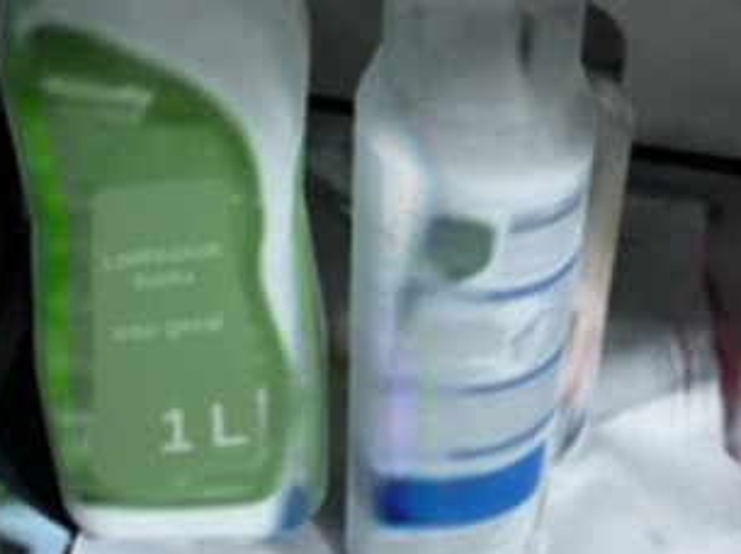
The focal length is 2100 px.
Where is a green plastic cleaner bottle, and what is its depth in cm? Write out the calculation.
Pixel: (229, 343)
Opposite edges: (34, 275), (315, 259)
Span in pixels = sqrt((315 - 34)^2 + (275 - 259)^2) = 281 px
True span ≈ 7.4 cm
Distance from the camera = focal length * true span / span in pixels = 2100 * 7.4 / 281 = 55.3 cm
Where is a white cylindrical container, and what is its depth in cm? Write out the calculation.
Pixel: (499, 193)
Opposite edges: (350, 308), (573, 312)
Span in pixels = sqrt((573 - 350)^2 + (312 - 308)^2) = 223 px
True span ≈ 5.9 cm
Distance from the camera = focal length * true span / span in pixels = 2100 * 5.9 / 223 = 55.6 cm
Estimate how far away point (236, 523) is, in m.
0.637
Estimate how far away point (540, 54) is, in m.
0.487
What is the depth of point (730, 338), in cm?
72.9
